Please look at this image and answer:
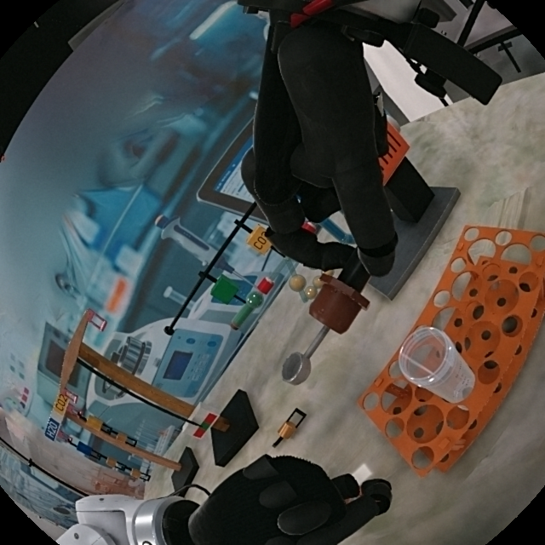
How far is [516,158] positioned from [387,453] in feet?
1.36

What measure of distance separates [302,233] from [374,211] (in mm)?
65

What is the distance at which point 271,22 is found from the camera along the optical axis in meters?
0.06

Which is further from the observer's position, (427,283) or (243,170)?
(427,283)

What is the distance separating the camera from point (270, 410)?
36.9 cm

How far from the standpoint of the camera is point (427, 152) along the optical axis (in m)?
0.39

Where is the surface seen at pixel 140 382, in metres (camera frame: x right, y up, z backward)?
(-0.235, -0.197, -0.350)

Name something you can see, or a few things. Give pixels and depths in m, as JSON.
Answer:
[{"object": "clear test tube", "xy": [433, 368], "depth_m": 0.126}, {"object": "orange rack", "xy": [434, 447], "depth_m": 0.102}, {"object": "wooden stand", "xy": [238, 431], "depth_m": 0.362}, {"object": "spoon", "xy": [346, 290], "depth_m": 0.133}]

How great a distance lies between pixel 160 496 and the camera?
449 mm

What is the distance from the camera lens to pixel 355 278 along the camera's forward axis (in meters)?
0.14

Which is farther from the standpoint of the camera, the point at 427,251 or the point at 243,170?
the point at 427,251

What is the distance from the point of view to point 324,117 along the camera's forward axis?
77mm

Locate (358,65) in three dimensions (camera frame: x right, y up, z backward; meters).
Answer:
(0.033, 0.078, -0.062)

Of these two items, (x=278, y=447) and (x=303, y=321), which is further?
(x=303, y=321)

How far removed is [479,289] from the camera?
18.0 cm

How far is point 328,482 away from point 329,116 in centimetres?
20.5

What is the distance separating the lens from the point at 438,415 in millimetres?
150

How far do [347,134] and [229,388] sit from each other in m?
0.60
